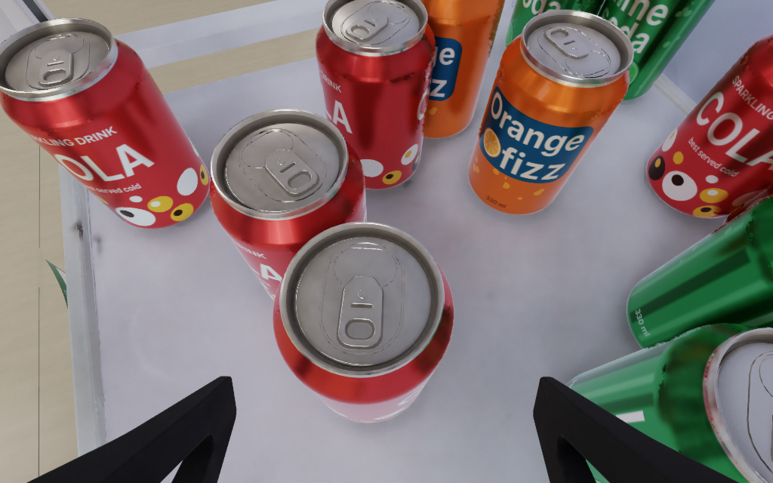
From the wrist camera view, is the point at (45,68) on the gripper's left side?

Yep

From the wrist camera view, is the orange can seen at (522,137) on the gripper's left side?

Nope

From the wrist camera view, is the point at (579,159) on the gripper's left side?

Nope

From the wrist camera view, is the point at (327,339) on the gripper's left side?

Yep

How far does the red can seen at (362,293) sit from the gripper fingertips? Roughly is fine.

About 3 cm

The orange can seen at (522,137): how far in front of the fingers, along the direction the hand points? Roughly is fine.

About 13 cm

